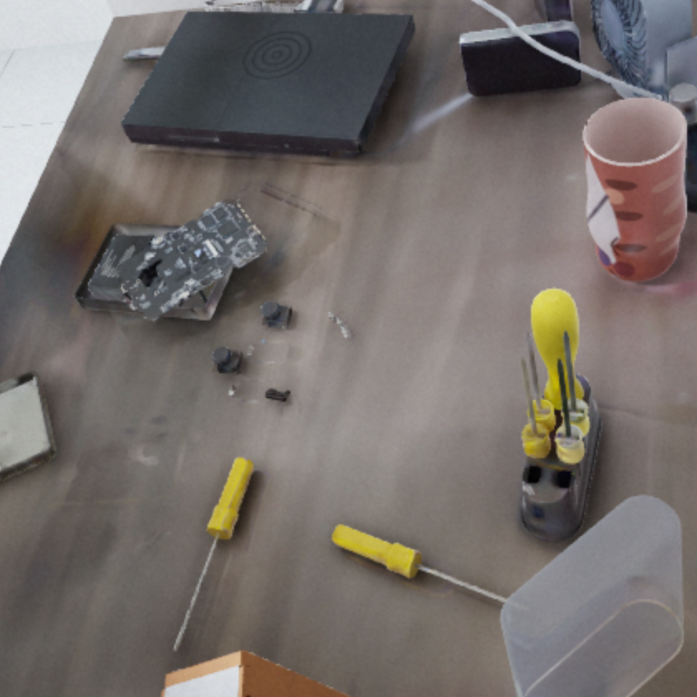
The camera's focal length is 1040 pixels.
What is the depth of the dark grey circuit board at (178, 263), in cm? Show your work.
True size ≈ 11.4 cm
Opposite edges: (128, 295), (250, 220)
Size in pixels = √((250 − 128)² + (295 − 220)²) = 143 px
Distance from the camera = focal length × true size / size in pixels = 1040 × 11.4 / 143 = 82.9 cm
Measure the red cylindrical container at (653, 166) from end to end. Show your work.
True size ≈ 12.6 cm
Opposite edges: (634, 98), (634, 281)
Size in pixels = 281 − 98 = 183 px
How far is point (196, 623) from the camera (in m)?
0.666
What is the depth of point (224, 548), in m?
0.694
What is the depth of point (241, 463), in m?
0.713
